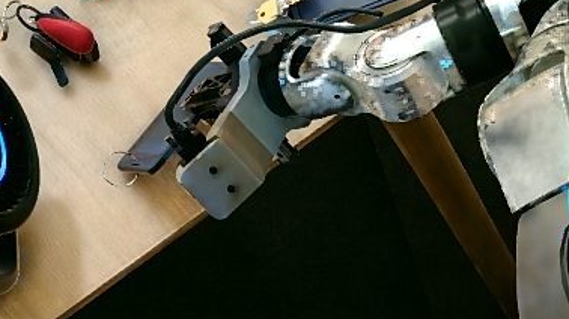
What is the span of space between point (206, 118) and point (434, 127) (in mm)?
444

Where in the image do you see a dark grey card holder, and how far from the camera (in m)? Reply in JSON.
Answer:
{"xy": [142, 152], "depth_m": 1.634}

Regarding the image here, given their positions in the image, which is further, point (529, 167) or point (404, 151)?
point (404, 151)

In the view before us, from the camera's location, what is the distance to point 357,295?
2.42 meters

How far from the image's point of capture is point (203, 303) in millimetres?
2430

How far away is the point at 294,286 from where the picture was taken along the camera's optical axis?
7.971ft

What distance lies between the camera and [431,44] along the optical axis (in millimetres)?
1441

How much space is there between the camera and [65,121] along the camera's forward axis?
1684 mm

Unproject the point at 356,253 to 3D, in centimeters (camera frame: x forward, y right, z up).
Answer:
(244.2, 8.2, -10.8)

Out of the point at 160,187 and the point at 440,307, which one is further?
the point at 440,307

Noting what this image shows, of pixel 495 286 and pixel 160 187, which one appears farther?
pixel 495 286

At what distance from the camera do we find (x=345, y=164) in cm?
249.5

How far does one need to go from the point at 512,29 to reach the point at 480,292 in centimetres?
100.6

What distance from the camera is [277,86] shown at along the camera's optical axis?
151.9cm

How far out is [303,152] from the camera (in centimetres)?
250.7

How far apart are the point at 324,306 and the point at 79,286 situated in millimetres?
826

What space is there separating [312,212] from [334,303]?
0.385 ft

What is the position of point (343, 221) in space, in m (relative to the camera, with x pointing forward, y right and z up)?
(2.461, 0.069, -0.072)
